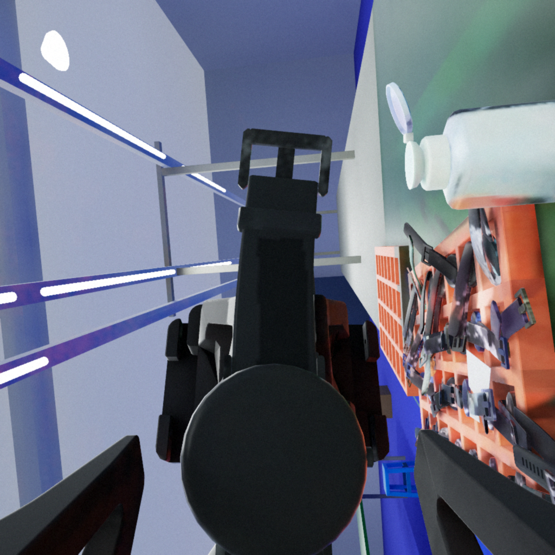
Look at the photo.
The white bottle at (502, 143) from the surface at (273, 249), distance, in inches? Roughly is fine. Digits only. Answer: 10
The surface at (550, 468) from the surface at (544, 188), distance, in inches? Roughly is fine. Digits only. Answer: 8
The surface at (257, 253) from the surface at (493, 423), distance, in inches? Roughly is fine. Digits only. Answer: 16
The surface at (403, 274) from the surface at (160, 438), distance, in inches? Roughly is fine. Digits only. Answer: 34
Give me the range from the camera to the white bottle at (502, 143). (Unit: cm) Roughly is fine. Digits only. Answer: 32
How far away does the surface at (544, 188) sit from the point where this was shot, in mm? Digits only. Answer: 336
